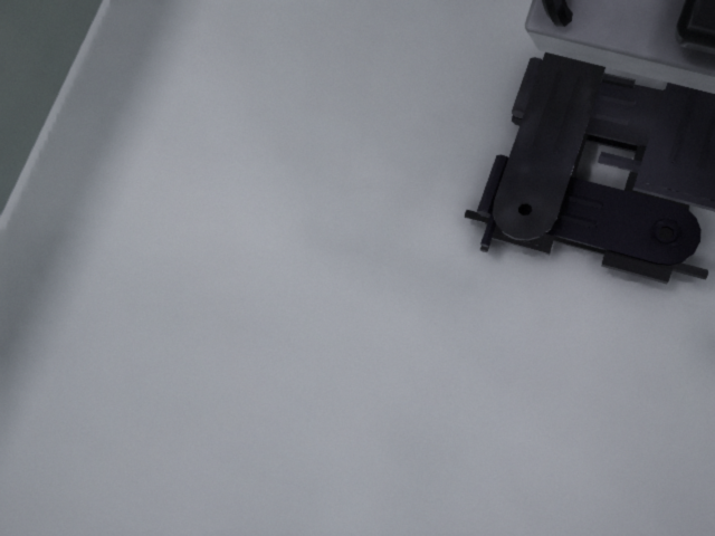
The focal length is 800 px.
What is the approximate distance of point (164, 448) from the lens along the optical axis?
15.87 inches

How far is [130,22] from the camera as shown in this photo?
48.4cm

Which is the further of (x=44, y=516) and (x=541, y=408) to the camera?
(x=44, y=516)

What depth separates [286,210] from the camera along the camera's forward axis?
42.6 cm

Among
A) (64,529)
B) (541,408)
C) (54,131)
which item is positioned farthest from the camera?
(54,131)

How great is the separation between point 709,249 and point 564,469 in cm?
12.3

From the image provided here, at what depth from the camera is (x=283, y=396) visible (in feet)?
1.304

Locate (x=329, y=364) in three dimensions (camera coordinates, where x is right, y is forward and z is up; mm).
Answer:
(-14, 397, -48)

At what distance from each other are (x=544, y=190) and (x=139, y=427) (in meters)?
0.234

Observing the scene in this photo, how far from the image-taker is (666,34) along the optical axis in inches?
5.75

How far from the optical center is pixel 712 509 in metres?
0.342

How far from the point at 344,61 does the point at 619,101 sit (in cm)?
14.9

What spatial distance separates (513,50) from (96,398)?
286mm

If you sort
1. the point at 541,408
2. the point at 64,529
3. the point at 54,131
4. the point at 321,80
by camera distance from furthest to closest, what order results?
the point at 54,131 > the point at 321,80 > the point at 64,529 > the point at 541,408

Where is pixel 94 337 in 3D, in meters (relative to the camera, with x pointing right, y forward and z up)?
(-0.141, 0.429, -0.037)

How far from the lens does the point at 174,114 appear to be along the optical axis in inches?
18.04

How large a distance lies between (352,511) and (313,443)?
0.037 m

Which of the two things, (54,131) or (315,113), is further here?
(54,131)

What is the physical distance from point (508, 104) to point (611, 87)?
0.052m

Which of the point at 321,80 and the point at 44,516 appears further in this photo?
the point at 321,80

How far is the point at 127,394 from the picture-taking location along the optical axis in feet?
1.363

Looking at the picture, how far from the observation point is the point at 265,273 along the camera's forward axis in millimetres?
418

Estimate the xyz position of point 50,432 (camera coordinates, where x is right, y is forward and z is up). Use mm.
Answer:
(-161, 419, -86)
